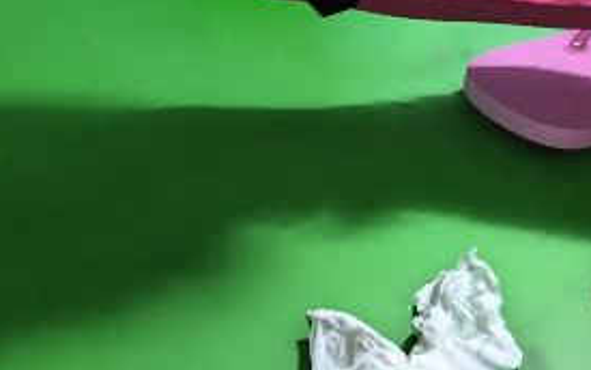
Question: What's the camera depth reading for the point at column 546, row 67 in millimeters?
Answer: It's about 651 mm away.

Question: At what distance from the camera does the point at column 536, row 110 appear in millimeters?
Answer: The depth is 617 mm.

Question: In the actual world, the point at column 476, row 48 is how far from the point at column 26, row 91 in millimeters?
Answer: I'd say 209 mm.

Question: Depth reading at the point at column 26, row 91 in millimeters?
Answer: Close to 626 mm.

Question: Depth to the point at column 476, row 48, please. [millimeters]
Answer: Roughly 684 mm.

